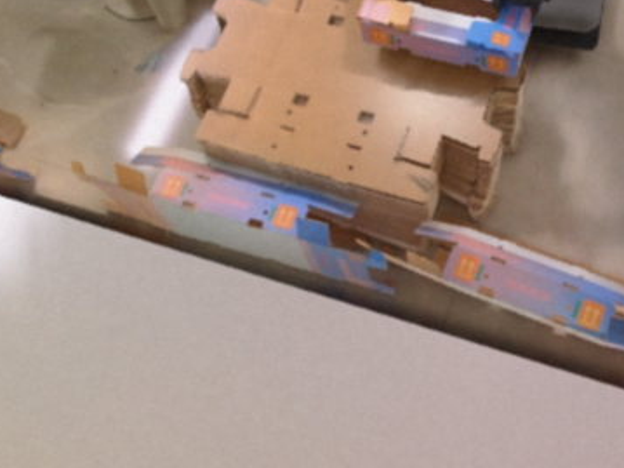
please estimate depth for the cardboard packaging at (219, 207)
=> Around 2.4 meters
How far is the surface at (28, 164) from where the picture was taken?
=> Around 2.8 meters
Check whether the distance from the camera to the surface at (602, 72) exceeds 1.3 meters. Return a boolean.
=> True
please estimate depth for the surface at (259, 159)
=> Around 2.4 meters
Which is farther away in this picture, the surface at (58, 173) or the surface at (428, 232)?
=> The surface at (58, 173)
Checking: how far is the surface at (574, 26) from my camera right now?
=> Around 2.5 meters
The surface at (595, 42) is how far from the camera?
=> Around 2.6 meters
